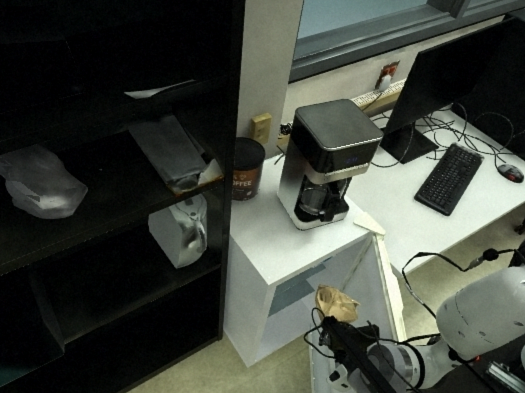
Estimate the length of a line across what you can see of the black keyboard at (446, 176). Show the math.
Physical span ~ 15.7 cm
Edge pixels: (433, 169), (466, 188)
Span in the image = sqrt((466 - 433)**2 + (188 - 169)**2) = 38 px
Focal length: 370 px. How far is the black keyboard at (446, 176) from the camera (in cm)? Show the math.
Distance = focal length * physical span / span in the image = 370 * 15.7 / 38 = 152.9 cm
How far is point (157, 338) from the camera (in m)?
1.838
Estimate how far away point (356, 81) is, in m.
1.668
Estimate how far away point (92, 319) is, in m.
1.182
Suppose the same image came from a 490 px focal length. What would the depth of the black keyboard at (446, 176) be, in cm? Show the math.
Distance = focal length * physical span / span in the image = 490 * 15.7 / 38 = 202.4 cm
